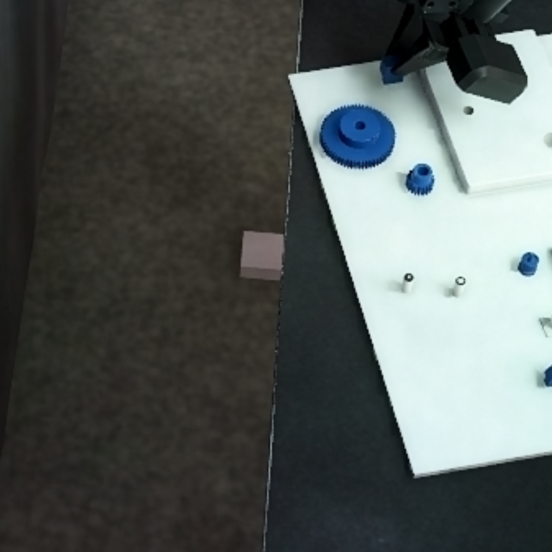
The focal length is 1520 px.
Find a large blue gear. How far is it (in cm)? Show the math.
Location: (352, 144)
Opposite edges: (321, 129), (394, 144)
Size in the image = sqrt((394 - 321)^2 + (144 - 129)^2) = 75 px
Actual size ≈ 6.2 cm
Depth = focal length * actual size / size in the image = 1520 * 6.2 / 75 = 125.7 cm
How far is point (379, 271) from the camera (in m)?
1.203
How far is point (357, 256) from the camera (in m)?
1.211
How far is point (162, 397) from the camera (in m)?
2.125
